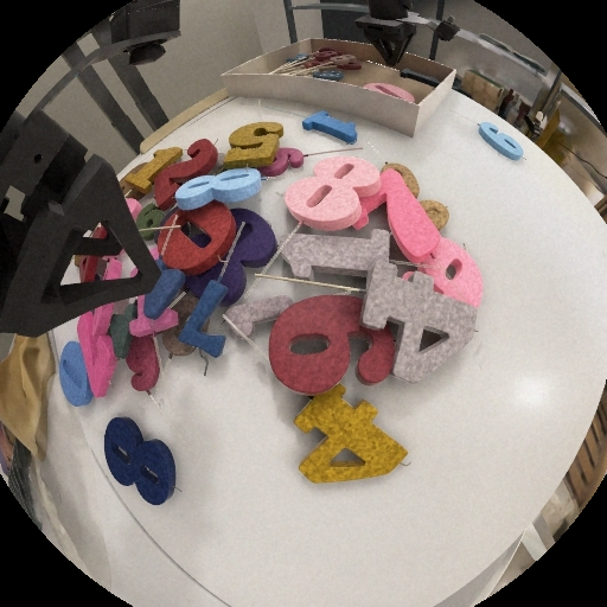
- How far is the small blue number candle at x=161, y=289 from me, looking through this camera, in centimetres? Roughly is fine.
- 14 cm
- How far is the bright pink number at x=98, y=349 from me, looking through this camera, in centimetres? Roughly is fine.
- 15 cm
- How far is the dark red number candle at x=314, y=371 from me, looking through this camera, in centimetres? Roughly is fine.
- 13 cm
